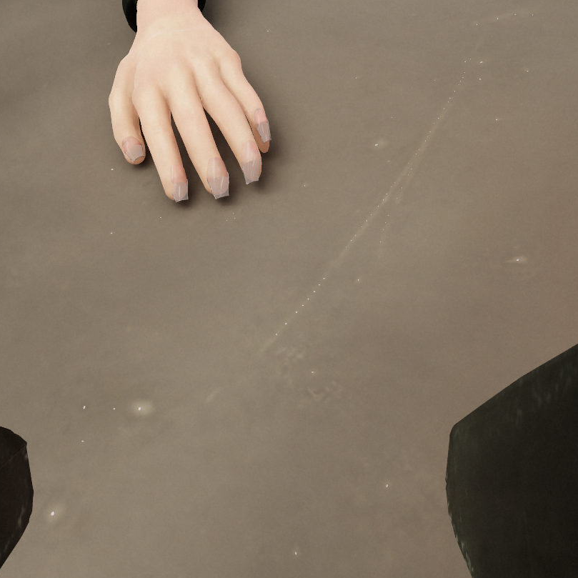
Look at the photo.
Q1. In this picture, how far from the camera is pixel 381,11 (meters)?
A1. About 0.468 meters from the camera.

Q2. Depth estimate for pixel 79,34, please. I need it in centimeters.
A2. About 52.1 centimeters from the camera.

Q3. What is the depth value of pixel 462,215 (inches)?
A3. It's 11.9 inches away.

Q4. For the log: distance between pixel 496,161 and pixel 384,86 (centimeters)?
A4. About 10.5 centimeters.

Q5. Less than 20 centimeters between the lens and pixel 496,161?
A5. No.

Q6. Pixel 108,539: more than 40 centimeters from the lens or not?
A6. No.

